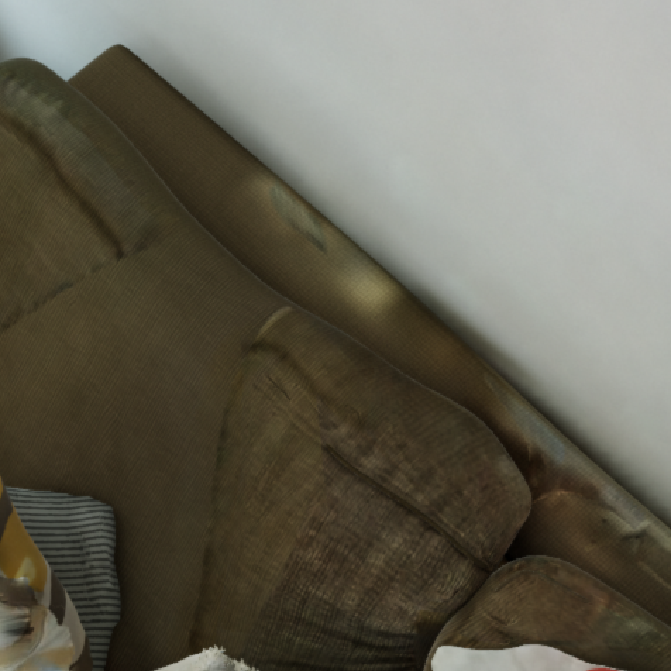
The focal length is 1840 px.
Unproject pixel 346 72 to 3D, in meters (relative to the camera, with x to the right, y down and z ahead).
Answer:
(0.008, -0.212, 1.490)

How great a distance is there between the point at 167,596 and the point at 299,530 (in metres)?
0.160

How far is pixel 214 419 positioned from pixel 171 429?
0.147 ft

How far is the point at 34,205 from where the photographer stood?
170.6cm

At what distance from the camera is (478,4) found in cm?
123.9

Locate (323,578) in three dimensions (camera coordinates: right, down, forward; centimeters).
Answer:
(-1.0, 21.3, 161.1)

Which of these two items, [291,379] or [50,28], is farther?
[50,28]

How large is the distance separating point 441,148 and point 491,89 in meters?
0.144

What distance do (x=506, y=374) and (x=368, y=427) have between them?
0.557ft

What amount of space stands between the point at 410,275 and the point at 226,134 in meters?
0.250

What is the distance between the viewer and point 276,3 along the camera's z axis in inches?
58.89

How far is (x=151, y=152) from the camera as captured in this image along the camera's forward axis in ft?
5.930

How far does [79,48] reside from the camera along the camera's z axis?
199.2 centimetres

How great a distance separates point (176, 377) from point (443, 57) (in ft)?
1.524

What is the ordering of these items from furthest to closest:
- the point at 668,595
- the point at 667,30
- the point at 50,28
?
the point at 50,28
the point at 668,595
the point at 667,30

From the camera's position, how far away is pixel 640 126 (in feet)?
3.907

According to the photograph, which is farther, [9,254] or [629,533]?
[9,254]

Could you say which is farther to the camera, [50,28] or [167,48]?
[50,28]

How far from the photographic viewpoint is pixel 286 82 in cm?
160.3

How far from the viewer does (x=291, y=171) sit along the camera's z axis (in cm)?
175.8

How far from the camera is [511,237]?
1.475 meters

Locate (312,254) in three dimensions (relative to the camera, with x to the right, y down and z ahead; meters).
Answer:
(-0.022, -0.077, 1.746)

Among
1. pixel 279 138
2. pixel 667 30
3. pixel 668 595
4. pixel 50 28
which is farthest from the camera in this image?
pixel 50 28
